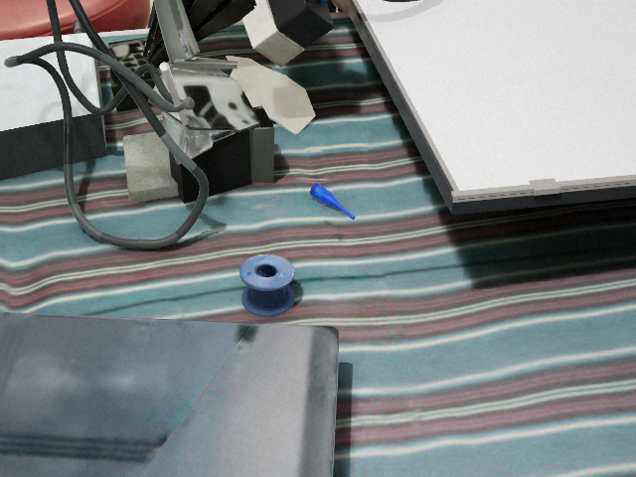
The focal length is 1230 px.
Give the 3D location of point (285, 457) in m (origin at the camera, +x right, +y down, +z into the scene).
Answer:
(-0.015, 0.099, 0.555)

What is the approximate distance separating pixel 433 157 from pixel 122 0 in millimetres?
781

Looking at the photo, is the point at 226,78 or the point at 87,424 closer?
the point at 87,424

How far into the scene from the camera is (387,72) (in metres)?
0.738

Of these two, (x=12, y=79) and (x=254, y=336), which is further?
(x=12, y=79)

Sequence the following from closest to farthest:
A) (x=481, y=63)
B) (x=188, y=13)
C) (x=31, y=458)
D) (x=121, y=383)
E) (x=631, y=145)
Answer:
(x=31, y=458)
(x=121, y=383)
(x=631, y=145)
(x=481, y=63)
(x=188, y=13)

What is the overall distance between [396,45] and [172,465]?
1.078ft

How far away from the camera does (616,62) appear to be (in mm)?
754

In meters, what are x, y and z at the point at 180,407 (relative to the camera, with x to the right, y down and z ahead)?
(-0.065, 0.080, 0.579)

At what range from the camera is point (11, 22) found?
4.272 feet

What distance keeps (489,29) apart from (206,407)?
0.340m

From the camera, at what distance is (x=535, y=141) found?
67.4cm

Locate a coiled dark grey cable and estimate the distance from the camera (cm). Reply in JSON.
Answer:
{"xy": [122, 74], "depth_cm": 66.8}

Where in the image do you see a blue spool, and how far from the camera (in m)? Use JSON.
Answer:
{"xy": [259, 278], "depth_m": 0.669}

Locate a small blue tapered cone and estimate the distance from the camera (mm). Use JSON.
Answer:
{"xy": [317, 190], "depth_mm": 752}

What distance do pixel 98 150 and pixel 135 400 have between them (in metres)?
0.249

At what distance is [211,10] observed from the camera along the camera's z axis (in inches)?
31.78

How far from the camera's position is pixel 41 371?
0.597 meters

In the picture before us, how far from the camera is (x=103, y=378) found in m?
0.594

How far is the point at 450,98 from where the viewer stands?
711 millimetres
